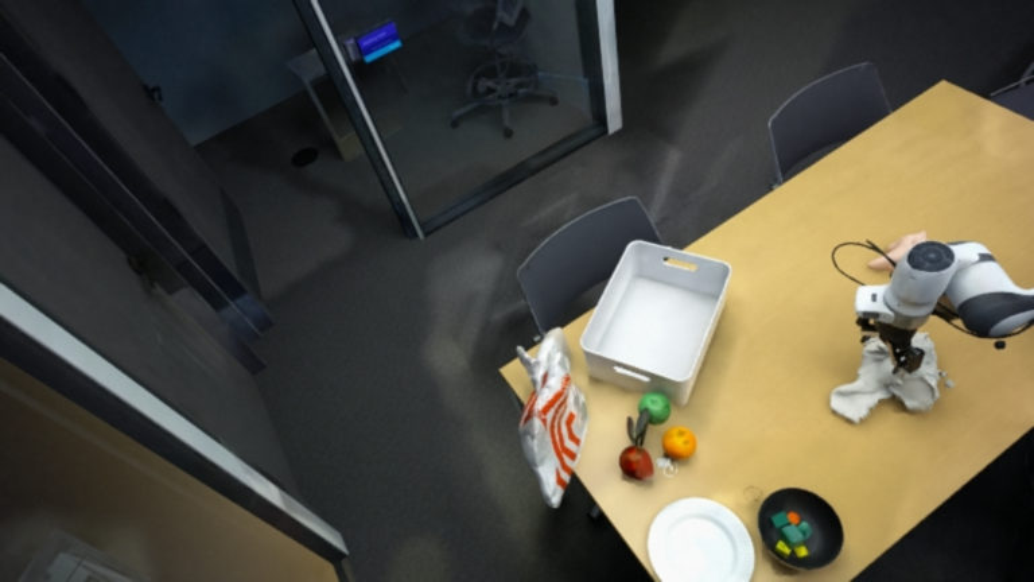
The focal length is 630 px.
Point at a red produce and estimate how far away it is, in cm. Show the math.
Position in the image: (630, 457)
Edges: (632, 419), (637, 479)
Apparent span = √((637 - 632)² + (479 - 419)²) = 60 px
Actual span ≈ 14.6 cm
Distance from the camera = focal length × actual span / apparent span = 630 × 14.6 / 60 = 153.3 cm
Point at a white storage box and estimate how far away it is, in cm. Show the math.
Position in the image: (655, 295)
Edges: (626, 389), (680, 250)
Apparent span = √((680 - 626)² + (389 - 250)²) = 149 px
Actual span ≈ 41.2 cm
Distance from the camera = focal length × actual span / apparent span = 630 × 41.2 / 149 = 174.2 cm
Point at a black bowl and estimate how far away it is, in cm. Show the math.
Position in the image: (830, 524)
Edges: (801, 489), (801, 569)
Apparent span = 569 - 489 = 80 px
Actual span ≈ 16.6 cm
Distance from the camera = focal length × actual span / apparent span = 630 × 16.6 / 80 = 130.7 cm
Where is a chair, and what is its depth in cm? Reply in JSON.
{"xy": [847, 103], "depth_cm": 212.8}
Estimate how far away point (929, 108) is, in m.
2.104
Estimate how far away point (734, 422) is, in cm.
158.7
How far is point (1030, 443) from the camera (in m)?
2.353
